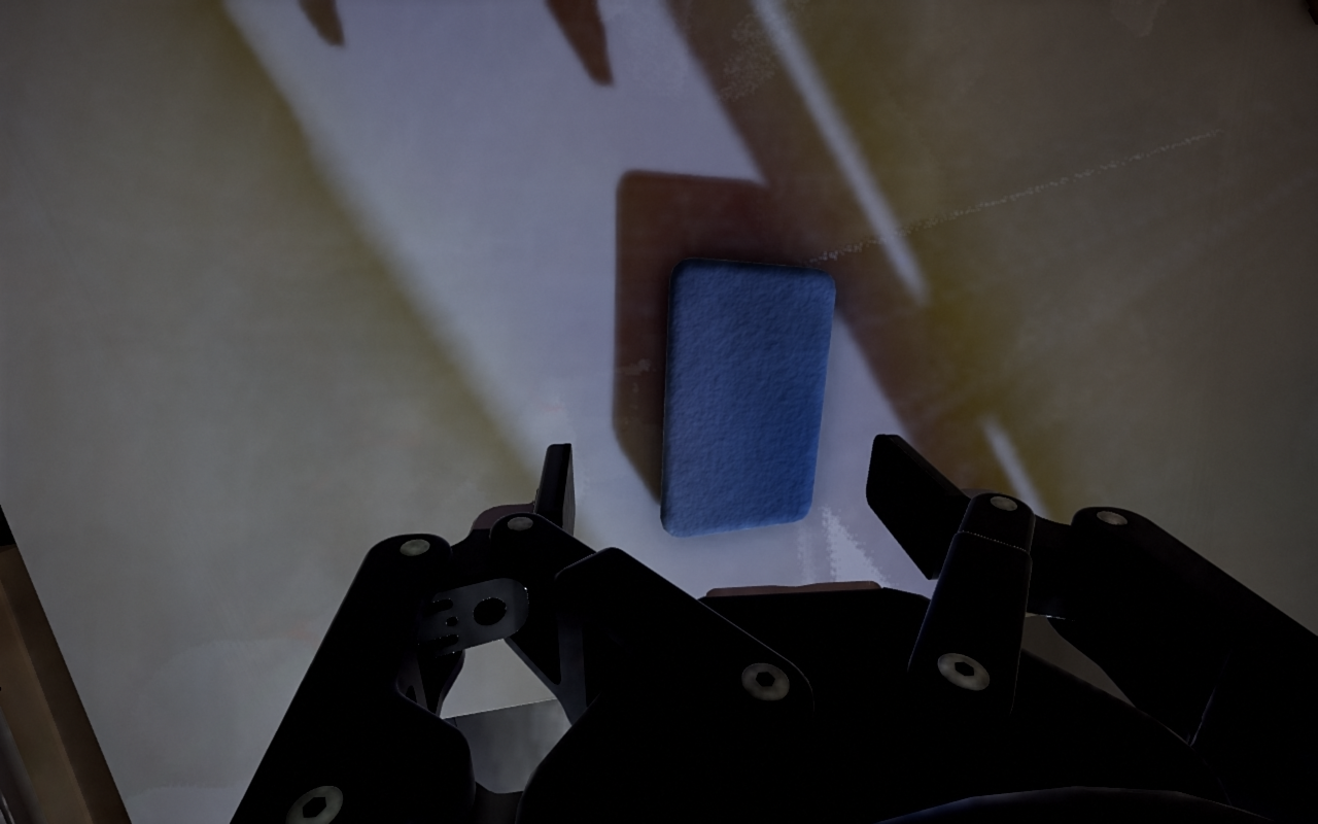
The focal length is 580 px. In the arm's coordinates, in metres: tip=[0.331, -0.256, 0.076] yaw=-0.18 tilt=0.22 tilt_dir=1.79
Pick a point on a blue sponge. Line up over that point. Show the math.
Blue sponge: at (723, 308)
Going straight down, the gripper lands at: (708, 421)
Error right in the picture ≈ 0.005 m
Error up in the picture ≈ 0.041 m
Picture right, in the arm's axes = (cos(yaw), sin(yaw)) = (cos(-0.18), sin(-0.18)) = (0.984, -0.179)
Picture up, in the arm's axes = (-sin(yaw), cos(yaw)) = (0.179, 0.984)
Move = error right · picture right + error up · picture up = 0.005 · (0.984, -0.179) + 0.041 · (0.179, 0.984) = (0.012, 0.039) m
New position = tip + move = (0.331, -0.256) + (0.012, 0.039) = (0.343, -0.217) m
Distance to move = √(0.012² + 0.039²) = 0.041 m
Lined up already (within 0.02 m)? 0.041 ≥ 0.02, so no
